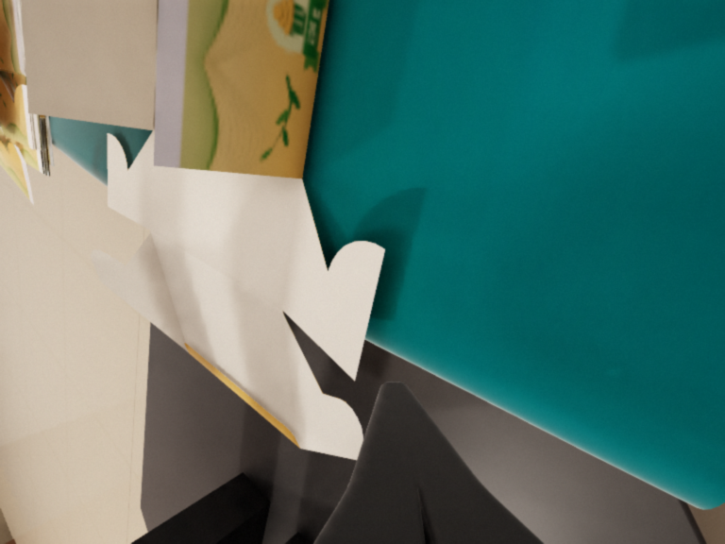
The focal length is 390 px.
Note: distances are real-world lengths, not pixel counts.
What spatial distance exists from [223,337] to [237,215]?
10.0 centimetres

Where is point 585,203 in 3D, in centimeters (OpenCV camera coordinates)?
(6.5, -2.0, 11.6)

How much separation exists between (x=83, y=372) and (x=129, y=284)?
153.0 centimetres

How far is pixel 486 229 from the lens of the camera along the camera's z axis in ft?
0.441

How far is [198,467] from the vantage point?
0.519m

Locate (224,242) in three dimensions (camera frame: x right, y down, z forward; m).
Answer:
(-0.079, -0.017, 0.224)

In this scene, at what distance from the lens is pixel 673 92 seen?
0.100m

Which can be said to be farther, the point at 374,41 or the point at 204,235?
the point at 204,235

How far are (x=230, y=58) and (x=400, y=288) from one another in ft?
0.343

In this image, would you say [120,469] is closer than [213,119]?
No

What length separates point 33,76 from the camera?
7.93 inches

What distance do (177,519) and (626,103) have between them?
476 millimetres

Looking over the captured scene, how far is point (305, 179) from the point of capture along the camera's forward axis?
182 mm

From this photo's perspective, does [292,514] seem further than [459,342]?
Yes

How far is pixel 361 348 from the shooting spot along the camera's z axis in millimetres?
152

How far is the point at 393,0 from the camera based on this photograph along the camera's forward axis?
0.144m

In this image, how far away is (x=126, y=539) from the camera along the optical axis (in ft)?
4.834
